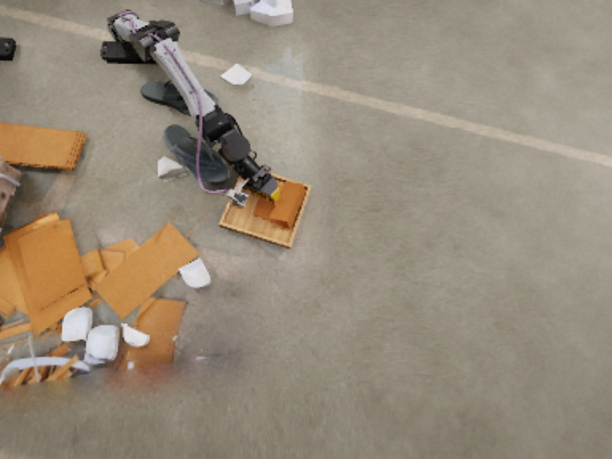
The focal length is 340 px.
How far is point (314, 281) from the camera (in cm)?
95.7
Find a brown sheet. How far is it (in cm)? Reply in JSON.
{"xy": [2, 278], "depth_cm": 86.8}
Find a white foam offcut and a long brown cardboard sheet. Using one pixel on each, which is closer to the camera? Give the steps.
White foam offcut: at (262, 13), depth: about 120.9 cm
Long brown cardboard sheet: at (39, 144), depth: about 97.6 cm
Depths: 97.6 < 120.9
Closer to the camera: long brown cardboard sheet
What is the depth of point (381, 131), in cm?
114.8
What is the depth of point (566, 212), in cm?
112.3
